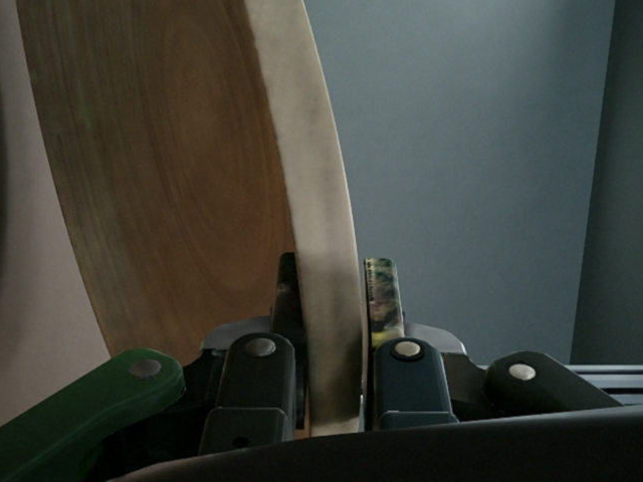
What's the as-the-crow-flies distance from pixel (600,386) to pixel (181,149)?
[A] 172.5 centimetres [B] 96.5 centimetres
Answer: [B] 96.5 centimetres
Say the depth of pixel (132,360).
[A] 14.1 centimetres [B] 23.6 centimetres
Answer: [A] 14.1 centimetres
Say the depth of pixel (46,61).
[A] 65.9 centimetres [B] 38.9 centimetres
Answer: [B] 38.9 centimetres
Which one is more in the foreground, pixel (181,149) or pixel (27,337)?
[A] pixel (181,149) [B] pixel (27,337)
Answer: [A] pixel (181,149)
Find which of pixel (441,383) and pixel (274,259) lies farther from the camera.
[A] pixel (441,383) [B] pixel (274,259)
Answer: [B] pixel (274,259)
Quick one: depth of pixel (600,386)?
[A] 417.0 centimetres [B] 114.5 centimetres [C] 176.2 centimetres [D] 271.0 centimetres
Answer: [B] 114.5 centimetres
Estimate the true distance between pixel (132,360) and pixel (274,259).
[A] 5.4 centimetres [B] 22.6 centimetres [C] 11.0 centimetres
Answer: [C] 11.0 centimetres
